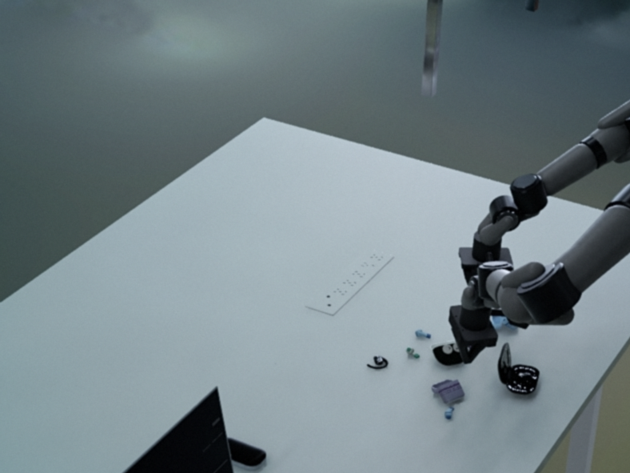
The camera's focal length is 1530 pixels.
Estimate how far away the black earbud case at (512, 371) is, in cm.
306.0
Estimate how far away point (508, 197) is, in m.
2.995
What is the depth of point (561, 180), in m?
2.974
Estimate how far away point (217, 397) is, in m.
2.580
